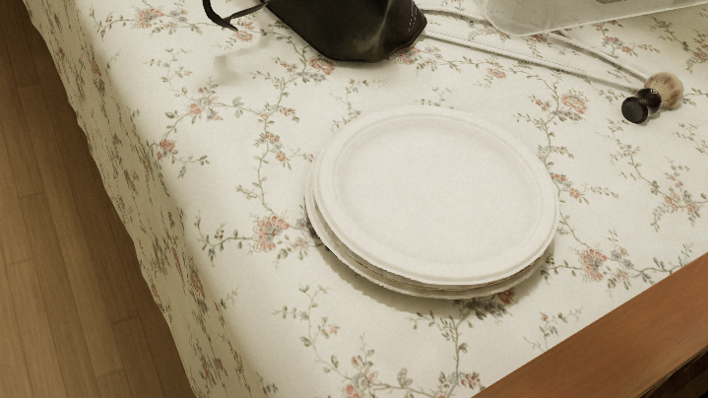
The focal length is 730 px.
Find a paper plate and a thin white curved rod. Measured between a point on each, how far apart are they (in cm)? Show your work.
Paper plate: pixel (475, 206), depth ≈ 75.7 cm
Thin white curved rod: pixel (492, 50), depth ≈ 100.1 cm
Offset across the image ≈ 19.5 cm
Depth offset = 100.1 − 75.7 = 24.4 cm
Total distance = √(offset across the image² + depth offset²) = √(19.5² + 24.4²) = 31.2 cm
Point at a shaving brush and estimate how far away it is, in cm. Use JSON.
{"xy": [656, 86], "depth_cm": 97.9}
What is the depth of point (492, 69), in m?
0.97
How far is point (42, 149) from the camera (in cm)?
166.3
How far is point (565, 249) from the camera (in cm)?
77.7
